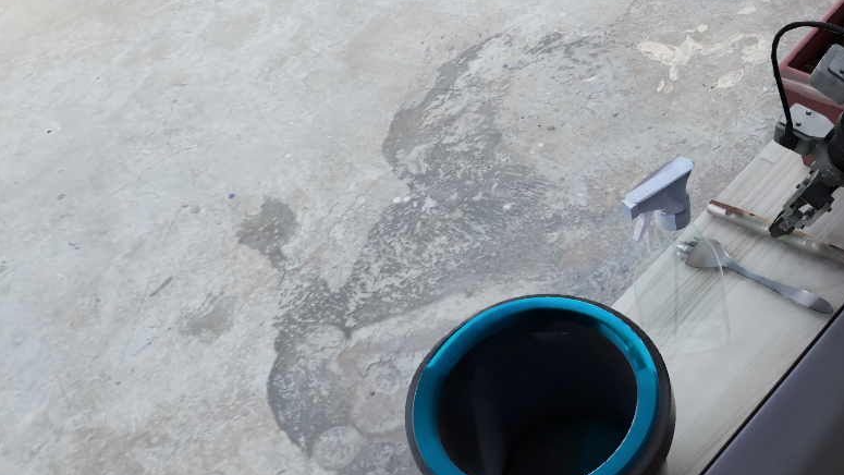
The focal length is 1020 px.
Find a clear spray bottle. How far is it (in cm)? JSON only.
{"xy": [672, 316], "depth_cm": 105.9}
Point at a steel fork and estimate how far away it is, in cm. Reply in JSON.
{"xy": [799, 294], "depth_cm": 114.1}
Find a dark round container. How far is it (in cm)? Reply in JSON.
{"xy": [560, 454], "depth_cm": 105.0}
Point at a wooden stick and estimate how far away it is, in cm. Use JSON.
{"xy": [736, 215], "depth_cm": 121.0}
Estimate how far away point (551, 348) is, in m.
1.00
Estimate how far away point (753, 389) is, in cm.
108.1
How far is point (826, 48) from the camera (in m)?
1.19
